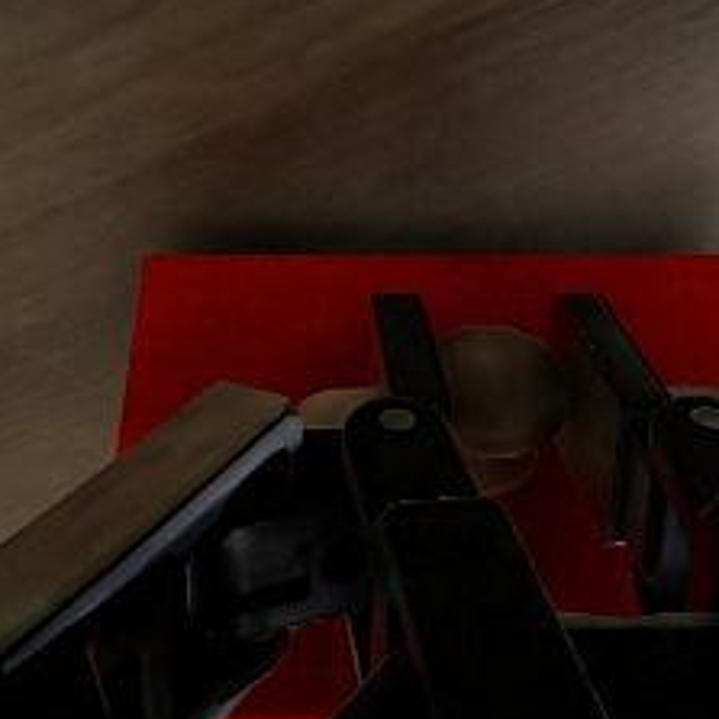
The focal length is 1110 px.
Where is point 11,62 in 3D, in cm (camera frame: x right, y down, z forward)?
(-6.0, -5.1, 18.5)

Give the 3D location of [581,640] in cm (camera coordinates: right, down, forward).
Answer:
(1.9, 2.4, 9.8)

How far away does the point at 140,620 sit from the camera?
0.102m

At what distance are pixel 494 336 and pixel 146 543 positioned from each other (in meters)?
0.077

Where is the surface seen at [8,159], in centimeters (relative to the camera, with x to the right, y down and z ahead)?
(-6.6, -3.7, 20.1)

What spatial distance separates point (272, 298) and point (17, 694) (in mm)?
117

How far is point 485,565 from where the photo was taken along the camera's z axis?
95 millimetres

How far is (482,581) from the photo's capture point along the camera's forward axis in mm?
93

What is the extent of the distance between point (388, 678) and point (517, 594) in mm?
13

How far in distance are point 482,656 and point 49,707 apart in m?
0.033

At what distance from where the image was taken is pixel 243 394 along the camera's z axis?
0.399 ft

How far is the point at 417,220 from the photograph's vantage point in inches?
8.54

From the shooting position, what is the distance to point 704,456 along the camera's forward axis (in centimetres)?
12.1

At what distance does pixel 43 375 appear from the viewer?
0.247 meters

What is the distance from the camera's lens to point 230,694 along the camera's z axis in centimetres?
12.2

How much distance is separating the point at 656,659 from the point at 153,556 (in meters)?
0.044

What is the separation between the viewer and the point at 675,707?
0.091 m

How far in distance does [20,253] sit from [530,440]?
0.115 meters
